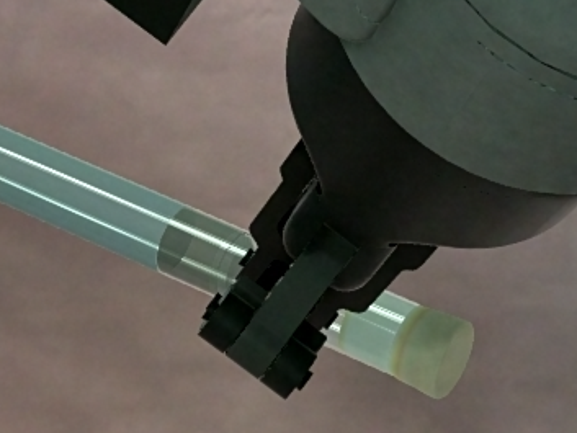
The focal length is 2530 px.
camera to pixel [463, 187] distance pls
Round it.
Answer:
Pixel [463, 187] sits 0.51 m from the camera.
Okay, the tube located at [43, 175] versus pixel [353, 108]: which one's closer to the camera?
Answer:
Out of the tube located at [43, 175] and pixel [353, 108], closest to the camera is pixel [353, 108].
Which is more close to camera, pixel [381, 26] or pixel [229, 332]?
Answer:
When pixel [381, 26] and pixel [229, 332] are compared by distance to the camera, the closer is pixel [381, 26].
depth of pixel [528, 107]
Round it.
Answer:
In camera coordinates, pixel [528, 107] has a depth of 0.46 m.
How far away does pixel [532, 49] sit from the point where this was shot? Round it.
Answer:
The distance from the camera to pixel [532, 49] is 0.45 m.
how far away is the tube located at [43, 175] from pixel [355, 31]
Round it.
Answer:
Between pixel [355, 31] and the tube located at [43, 175], the distance is 0.21 m.
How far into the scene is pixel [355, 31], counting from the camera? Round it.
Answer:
The z-distance from the camera to pixel [355, 31] is 0.48 m.
